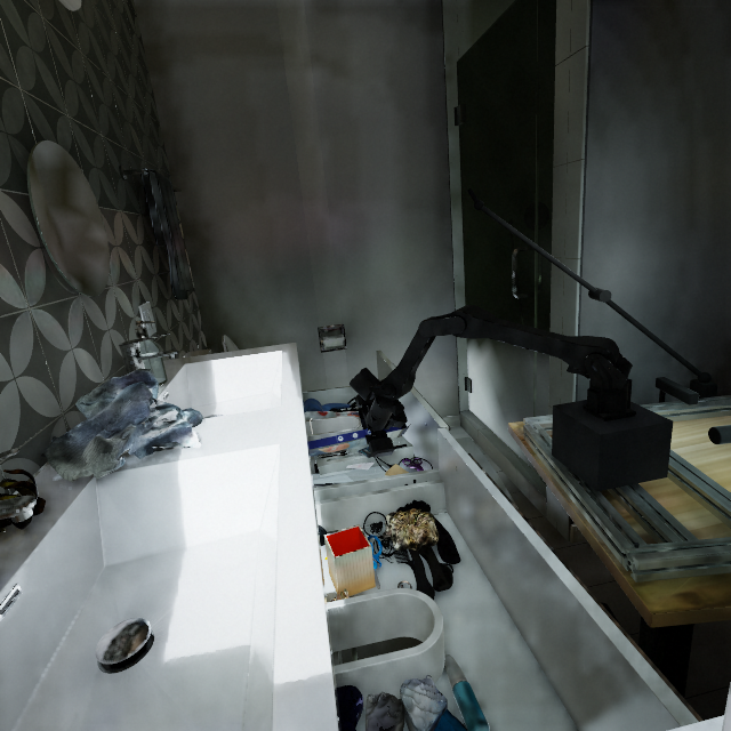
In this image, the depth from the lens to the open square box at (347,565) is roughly 0.78 m.
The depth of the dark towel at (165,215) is 1.70 m.
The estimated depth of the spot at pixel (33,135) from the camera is 0.98 m.
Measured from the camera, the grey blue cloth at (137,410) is 0.83 m away.
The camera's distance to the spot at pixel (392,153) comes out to 2.36 m.
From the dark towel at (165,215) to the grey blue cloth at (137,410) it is 1.14 m.
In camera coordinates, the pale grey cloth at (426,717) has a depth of 0.54 m.
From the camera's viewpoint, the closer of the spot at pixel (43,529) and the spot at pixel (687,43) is the spot at pixel (43,529).
